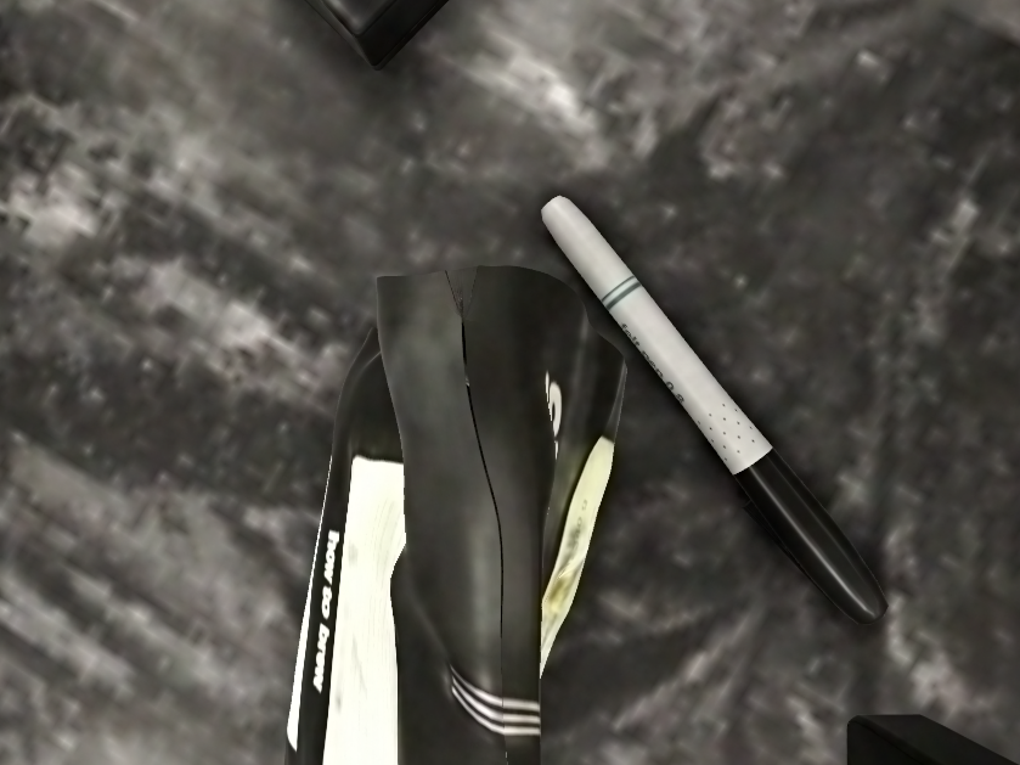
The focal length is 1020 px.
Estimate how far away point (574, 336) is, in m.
0.16
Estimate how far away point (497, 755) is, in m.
0.14
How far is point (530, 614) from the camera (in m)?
0.14
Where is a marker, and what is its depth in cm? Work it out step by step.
Location: (652, 324)
Edges: (545, 204), (754, 463)
Span in the image = √((754 − 545)² + (463 − 204)²) = 333 px
Physical span ≈ 8.6 cm
Distance from the camera = focal length × physical span ÷ span in the image = 1020 × 8.6 ÷ 333 = 26.3 cm
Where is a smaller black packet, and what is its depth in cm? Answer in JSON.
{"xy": [434, 532], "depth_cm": 14.4}
